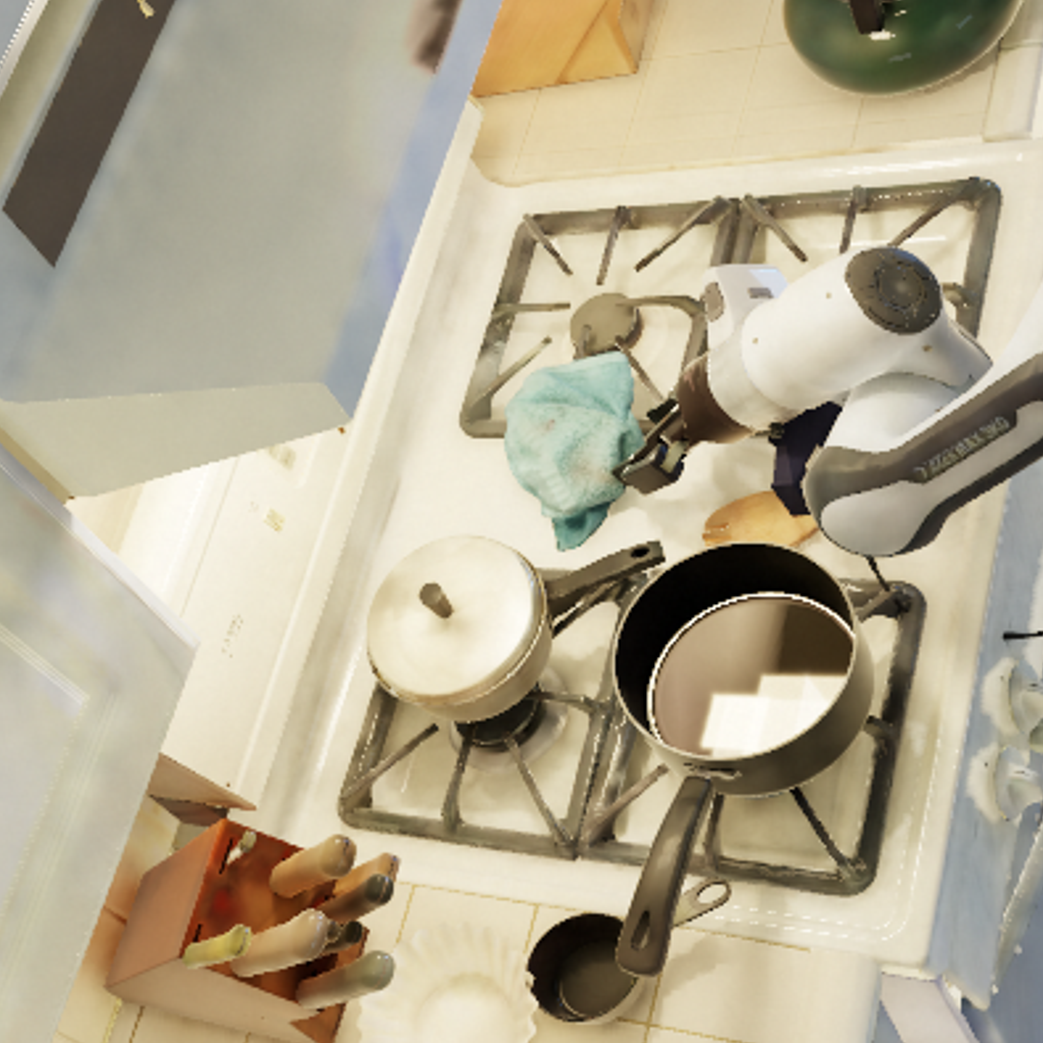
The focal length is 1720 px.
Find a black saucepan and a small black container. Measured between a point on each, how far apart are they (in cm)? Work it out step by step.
Black saucepan: at (714, 627), depth ≈ 137.9 cm
Small black container: at (574, 967), depth ≈ 132.7 cm
Offset in the image plane ≈ 28.9 cm
Depth offset = 137.9 − 132.7 = 5.2 cm
Straight-line distance = √(offset in the image plane² + depth offset²) = √(28.9² + 5.2²) = 29.4 cm
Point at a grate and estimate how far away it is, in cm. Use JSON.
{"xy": [384, 822], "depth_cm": 147.5}
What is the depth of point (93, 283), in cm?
88.1
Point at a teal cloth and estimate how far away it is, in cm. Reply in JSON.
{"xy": [571, 450], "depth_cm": 151.7}
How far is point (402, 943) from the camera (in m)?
1.349
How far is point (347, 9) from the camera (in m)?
0.939
